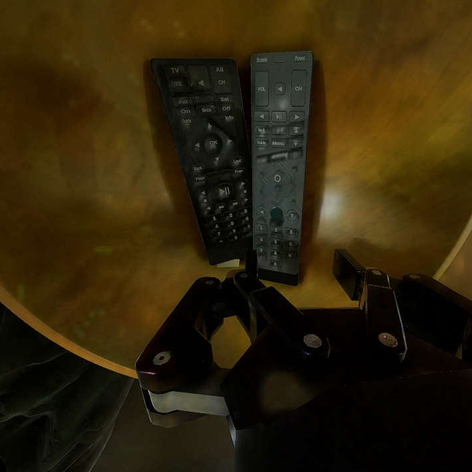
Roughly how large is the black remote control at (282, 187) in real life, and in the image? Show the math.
Physical size ≈ 18.4 cm
Edge pixels: (282, 52), (282, 283)
Size in the image = 283 − 52 = 231 px
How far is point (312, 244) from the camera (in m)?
0.23
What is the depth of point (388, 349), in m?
0.07
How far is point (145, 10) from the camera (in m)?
0.12
